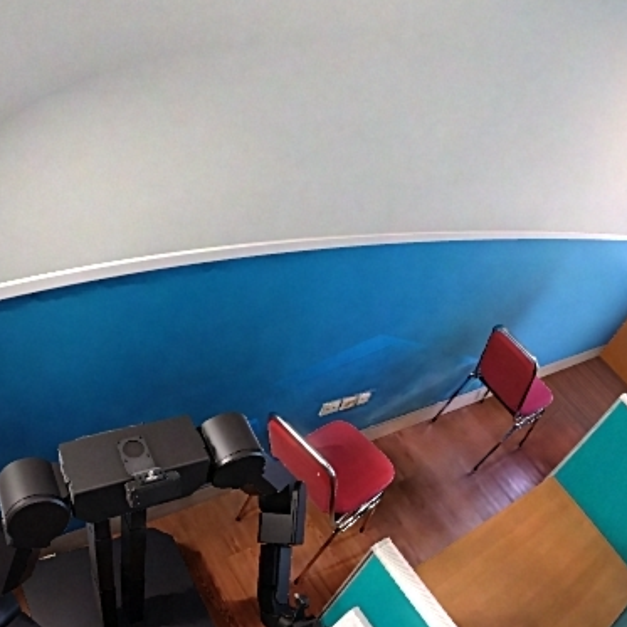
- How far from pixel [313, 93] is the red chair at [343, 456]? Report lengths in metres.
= 1.43
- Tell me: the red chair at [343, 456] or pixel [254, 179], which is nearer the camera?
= pixel [254, 179]
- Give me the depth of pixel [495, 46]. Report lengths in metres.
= 1.53
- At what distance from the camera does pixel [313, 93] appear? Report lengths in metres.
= 1.34
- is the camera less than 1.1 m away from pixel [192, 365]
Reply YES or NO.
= NO
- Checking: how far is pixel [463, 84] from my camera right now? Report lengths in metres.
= 1.58
